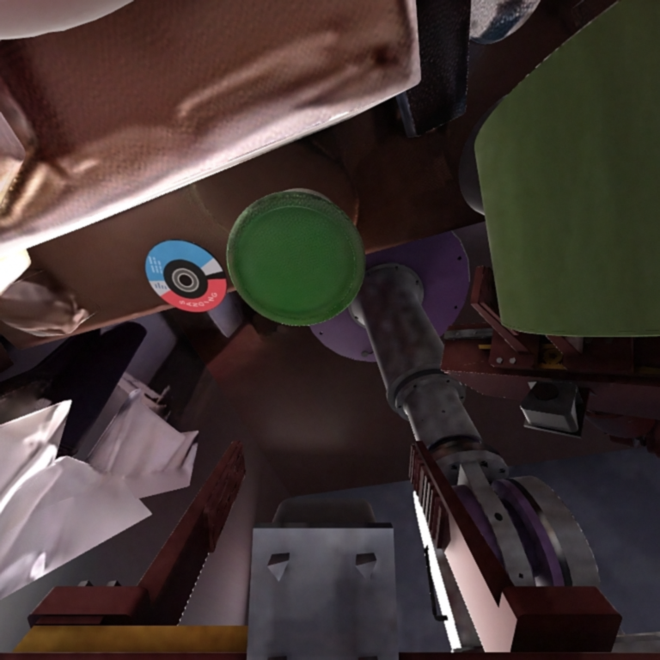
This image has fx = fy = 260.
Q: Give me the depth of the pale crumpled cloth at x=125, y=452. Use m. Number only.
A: 0.525
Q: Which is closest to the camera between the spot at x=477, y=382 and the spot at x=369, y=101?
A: spot at x=369, y=101
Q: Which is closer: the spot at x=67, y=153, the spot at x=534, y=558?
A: spot at x=67, y=153
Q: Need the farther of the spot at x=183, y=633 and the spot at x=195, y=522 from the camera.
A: spot at x=195, y=522
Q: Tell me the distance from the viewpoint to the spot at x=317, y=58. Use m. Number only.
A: 0.101
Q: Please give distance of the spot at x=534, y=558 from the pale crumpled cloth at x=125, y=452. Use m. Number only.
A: 0.678
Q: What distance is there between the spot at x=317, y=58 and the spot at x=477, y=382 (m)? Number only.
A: 0.244
